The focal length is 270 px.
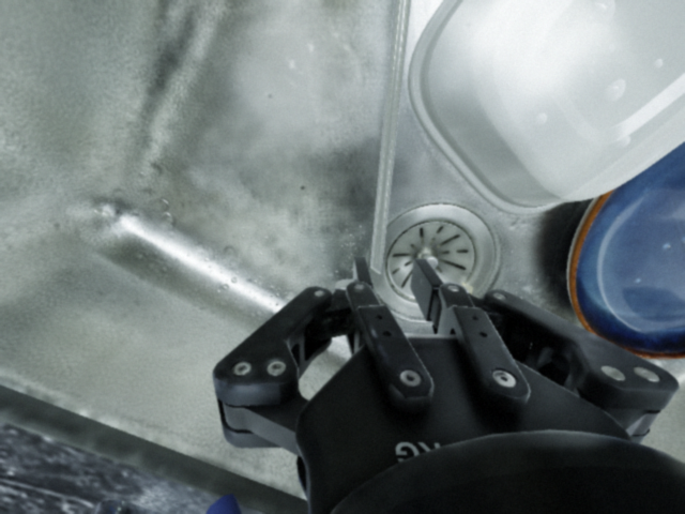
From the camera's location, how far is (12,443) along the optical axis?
11.7cm

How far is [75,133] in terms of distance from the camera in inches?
6.36

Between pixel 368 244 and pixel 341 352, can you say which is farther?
pixel 341 352

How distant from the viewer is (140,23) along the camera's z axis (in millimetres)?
154

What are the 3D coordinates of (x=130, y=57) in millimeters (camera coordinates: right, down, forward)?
(-127, -120, 161)

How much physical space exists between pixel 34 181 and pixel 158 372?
0.13 meters

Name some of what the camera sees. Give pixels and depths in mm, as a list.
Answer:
- clear straw [394,60]: 171 mm

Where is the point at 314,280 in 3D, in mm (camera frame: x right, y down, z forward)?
(-26, 21, 245)

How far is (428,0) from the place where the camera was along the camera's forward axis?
16.7 cm

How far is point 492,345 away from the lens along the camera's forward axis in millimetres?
82

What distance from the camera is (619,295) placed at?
0.23 m

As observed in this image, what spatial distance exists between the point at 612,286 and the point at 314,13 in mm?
313

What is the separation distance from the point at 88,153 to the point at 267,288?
0.506 feet

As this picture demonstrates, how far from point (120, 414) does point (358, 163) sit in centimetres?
20.8

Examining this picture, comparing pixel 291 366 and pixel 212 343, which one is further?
pixel 212 343

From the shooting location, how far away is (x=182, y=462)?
134mm

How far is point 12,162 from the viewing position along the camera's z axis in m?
0.14

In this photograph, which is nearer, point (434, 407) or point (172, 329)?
point (434, 407)
